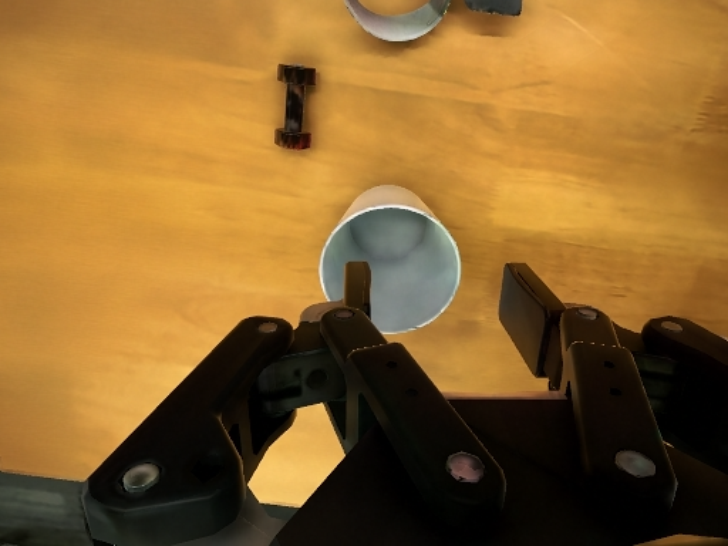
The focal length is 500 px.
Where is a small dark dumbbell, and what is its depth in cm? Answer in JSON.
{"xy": [299, 135], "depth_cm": 30.3}
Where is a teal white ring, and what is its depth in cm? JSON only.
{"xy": [383, 30], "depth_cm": 27.3}
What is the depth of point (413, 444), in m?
0.077
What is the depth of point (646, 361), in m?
0.119
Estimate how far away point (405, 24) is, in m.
0.282
